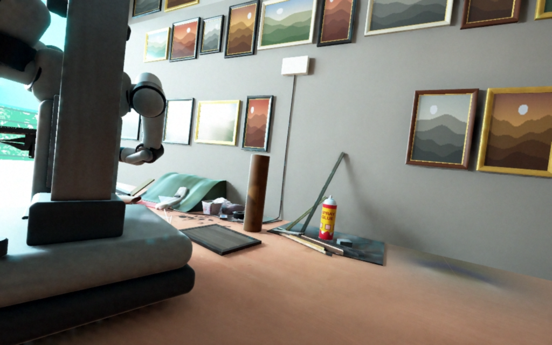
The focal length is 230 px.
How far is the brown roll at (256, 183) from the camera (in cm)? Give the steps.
Physical size ≈ 44.6 cm
Endpoints: (251, 232), (260, 155)
Apparent size = √((260 − 251)² + (232 − 155)²) = 78 px
Depth = focal length × physical size ÷ apparent size = 230 × 44.6 ÷ 78 = 131.5 cm
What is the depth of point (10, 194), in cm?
156.2
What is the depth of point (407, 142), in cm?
140.9
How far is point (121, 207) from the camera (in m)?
0.544
